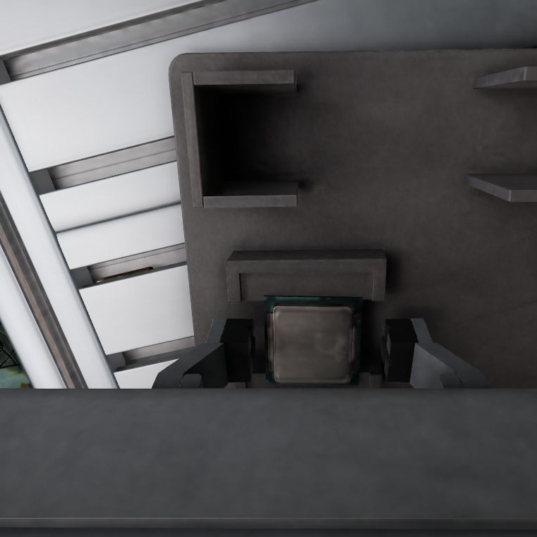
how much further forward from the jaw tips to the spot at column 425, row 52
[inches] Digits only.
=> 1.1
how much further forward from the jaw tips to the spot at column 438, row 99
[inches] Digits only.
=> 1.0
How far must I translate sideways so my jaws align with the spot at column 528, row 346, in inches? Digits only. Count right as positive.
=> +3.5
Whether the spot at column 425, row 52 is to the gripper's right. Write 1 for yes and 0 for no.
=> 1
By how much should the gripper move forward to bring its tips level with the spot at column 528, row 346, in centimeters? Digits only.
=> 0.8
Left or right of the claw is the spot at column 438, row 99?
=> right
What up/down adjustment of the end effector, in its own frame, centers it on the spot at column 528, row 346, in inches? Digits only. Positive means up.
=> -0.5
